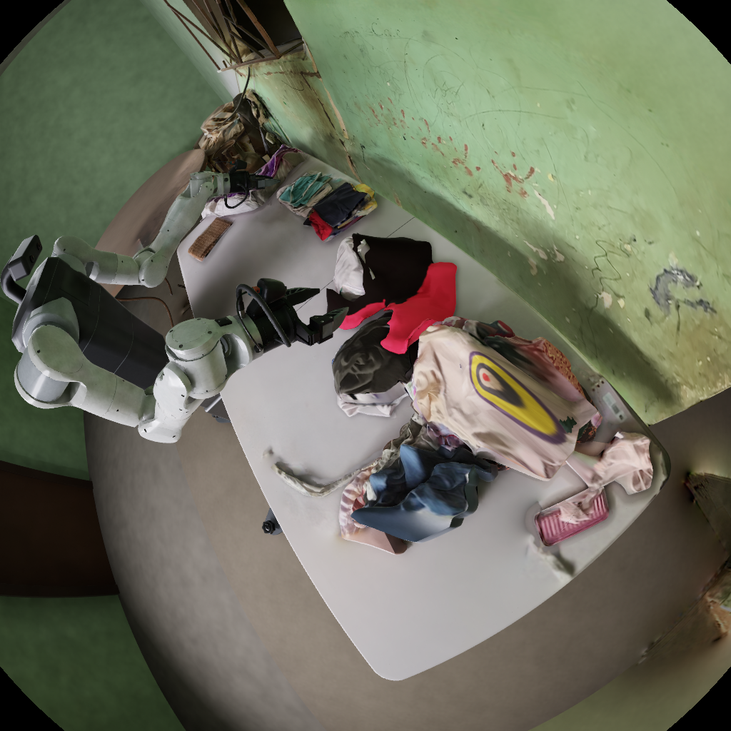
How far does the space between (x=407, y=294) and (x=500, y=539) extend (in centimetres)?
53.9

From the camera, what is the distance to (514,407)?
1.431 feet

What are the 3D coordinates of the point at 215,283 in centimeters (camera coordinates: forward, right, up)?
(103.7, -52.4, 28.9)

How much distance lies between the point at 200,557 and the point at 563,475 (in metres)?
1.854

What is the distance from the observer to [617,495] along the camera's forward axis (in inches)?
17.23

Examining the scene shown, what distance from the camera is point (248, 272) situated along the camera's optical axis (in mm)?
984

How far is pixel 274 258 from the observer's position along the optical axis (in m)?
0.961

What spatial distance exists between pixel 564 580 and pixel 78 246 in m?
1.299

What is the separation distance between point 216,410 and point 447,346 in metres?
0.806

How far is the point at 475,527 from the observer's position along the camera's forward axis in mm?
519

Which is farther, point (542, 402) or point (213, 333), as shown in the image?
point (542, 402)

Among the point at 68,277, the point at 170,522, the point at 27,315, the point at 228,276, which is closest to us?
the point at 27,315

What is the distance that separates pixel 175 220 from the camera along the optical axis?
81.2 centimetres

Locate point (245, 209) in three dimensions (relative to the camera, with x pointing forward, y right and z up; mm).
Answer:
(1121, -469, 612)

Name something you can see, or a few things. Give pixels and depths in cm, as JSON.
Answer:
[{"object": "blue garment", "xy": [410, 507], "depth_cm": 43.7}, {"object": "pale pink garment", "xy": [622, 461], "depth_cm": 44.5}, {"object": "light grey garment", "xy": [381, 408], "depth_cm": 65.2}, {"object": "cream garment", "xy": [446, 368], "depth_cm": 48.2}, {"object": "crumpled white garment", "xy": [348, 270], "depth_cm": 73.1}, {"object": "folded teal garment", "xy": [300, 186], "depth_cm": 101.4}]

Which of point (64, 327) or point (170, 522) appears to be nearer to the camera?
point (64, 327)

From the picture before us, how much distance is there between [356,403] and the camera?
2.223 ft

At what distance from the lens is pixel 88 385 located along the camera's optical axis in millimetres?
444
